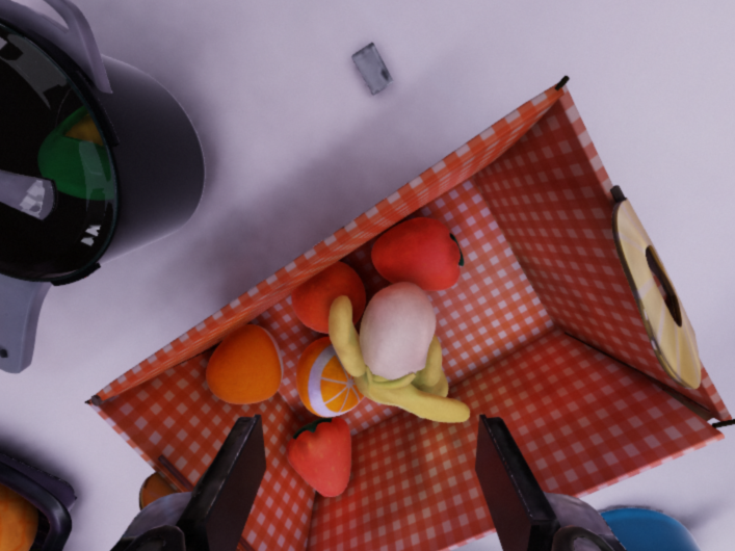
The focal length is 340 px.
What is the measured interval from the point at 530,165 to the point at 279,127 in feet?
0.52

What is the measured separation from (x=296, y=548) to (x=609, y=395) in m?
0.22

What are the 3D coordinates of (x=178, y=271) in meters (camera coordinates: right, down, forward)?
(-0.140, -0.003, 0.257)

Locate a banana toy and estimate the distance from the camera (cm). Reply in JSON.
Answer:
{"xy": [397, 319], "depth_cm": 17.4}

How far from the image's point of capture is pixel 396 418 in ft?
0.89

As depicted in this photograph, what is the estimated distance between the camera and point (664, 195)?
0.23 meters

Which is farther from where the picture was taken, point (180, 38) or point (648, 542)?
point (648, 542)

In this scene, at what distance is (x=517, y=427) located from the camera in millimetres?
211

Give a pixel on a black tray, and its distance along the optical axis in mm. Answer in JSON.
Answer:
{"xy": [53, 523], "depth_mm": 290}

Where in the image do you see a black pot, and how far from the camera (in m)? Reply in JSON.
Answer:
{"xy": [167, 146], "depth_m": 0.181}

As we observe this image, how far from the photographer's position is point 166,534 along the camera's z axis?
0.227ft

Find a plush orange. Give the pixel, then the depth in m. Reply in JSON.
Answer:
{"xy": [257, 372], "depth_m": 0.214}

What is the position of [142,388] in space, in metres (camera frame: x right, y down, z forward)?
(-0.127, 0.064, 0.197)

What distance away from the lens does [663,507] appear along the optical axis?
0.979 ft

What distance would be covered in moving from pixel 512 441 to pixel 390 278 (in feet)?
0.38

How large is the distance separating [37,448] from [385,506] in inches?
12.35

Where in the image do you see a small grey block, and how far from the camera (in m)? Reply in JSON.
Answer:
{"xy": [377, 76], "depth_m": 0.211}

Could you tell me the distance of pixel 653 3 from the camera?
19.9cm

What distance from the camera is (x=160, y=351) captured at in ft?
0.54

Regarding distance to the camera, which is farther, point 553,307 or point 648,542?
point 648,542

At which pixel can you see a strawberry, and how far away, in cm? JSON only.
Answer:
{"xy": [327, 458], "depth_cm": 23.0}

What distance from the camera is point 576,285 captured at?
19.1 cm
